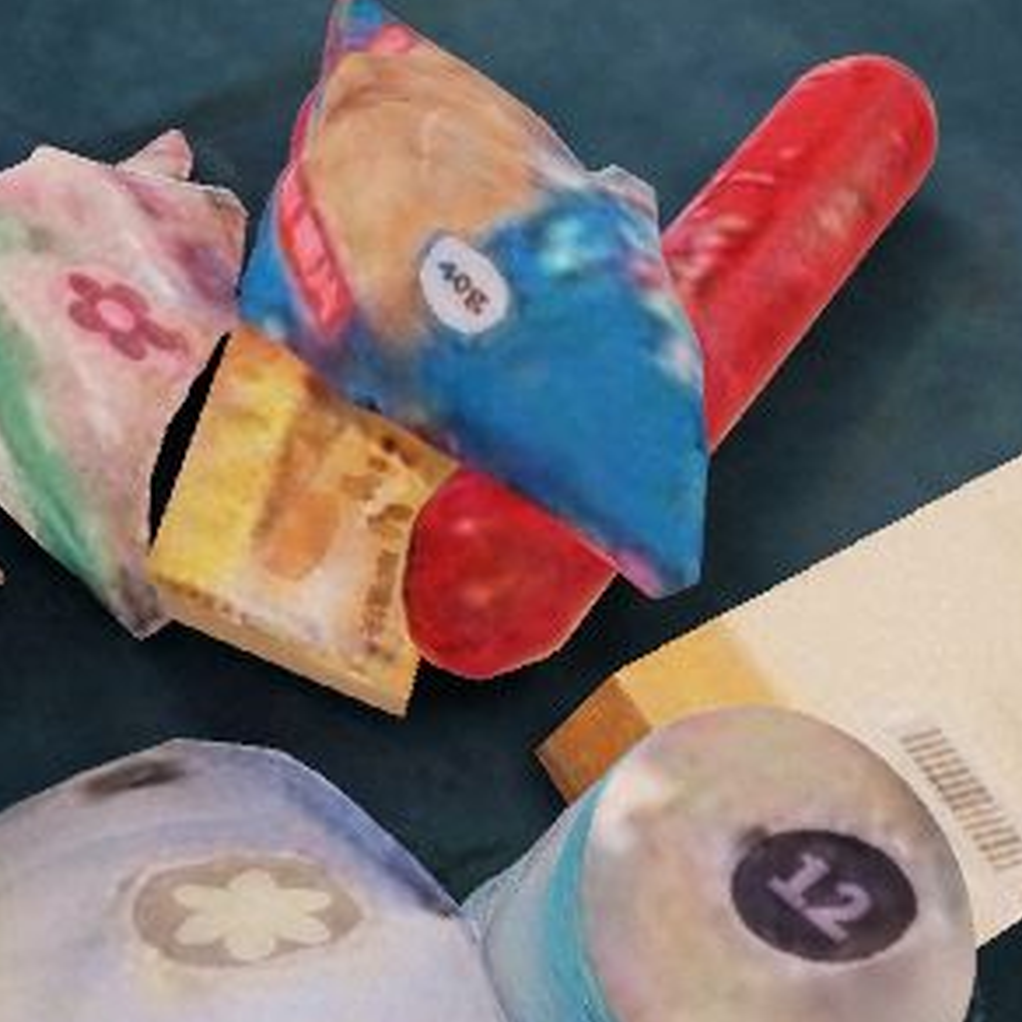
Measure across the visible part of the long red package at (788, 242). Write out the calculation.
Actual span: about 4.5 cm
Edges: (710, 182), (841, 283)
Apparent span = sqrt((841 - 710)^2 + (283 - 182)^2) = 165 px
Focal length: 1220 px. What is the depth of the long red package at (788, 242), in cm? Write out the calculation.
Depth = focal length * actual span / apparent span = 1220 * 4.5 / 165 = 33.3 cm
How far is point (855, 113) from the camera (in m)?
0.34
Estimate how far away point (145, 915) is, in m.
0.21
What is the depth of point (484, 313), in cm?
27.9
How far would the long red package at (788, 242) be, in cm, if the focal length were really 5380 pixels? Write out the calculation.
Depth = focal length * actual span / apparent span = 5380 * 4.5 / 165 = 146.7 cm
